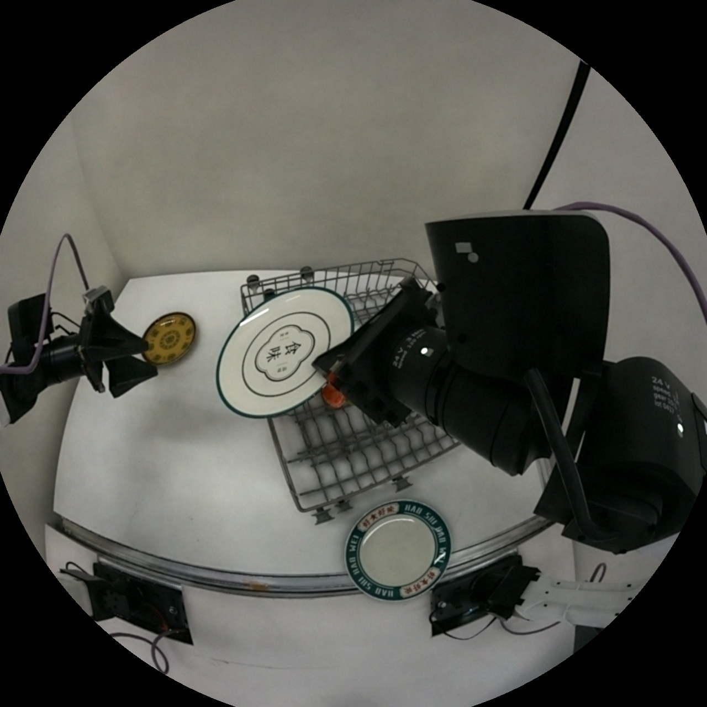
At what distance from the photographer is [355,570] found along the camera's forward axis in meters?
0.299

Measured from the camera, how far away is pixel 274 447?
0.412 m

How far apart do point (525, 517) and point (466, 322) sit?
567mm

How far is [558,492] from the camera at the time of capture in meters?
0.063

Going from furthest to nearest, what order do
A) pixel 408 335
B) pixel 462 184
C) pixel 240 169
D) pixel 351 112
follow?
pixel 462 184
pixel 240 169
pixel 351 112
pixel 408 335

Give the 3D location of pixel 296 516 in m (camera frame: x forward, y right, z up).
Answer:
(0.350, -0.092, -0.264)

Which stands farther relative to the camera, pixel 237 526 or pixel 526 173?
pixel 526 173

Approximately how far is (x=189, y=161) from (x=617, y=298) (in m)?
0.958

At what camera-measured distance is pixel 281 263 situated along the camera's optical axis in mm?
664

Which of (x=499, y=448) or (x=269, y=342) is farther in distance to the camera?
(x=269, y=342)

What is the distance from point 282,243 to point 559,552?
3.369 feet

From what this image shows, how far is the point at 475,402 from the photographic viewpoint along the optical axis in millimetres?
104

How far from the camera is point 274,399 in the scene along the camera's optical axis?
0.820 feet

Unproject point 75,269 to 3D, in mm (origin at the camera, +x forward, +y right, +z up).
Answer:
(349, -709, 213)

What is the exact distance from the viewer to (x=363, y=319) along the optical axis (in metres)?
0.593

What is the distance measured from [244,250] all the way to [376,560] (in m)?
0.753

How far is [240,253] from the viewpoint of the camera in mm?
615
